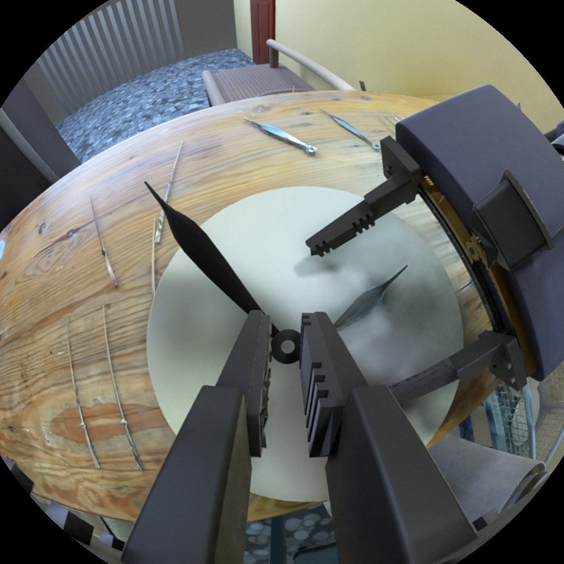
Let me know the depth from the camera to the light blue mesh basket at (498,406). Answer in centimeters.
About 34.5 cm from the camera.
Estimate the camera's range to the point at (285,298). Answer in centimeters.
The depth is 12.5 cm.
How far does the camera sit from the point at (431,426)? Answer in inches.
Depth: 3.9 in.
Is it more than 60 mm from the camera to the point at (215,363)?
yes
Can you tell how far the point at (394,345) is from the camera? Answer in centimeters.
About 11.7 cm from the camera.
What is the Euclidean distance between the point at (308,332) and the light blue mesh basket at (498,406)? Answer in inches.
Somewhere around 28.3 in.
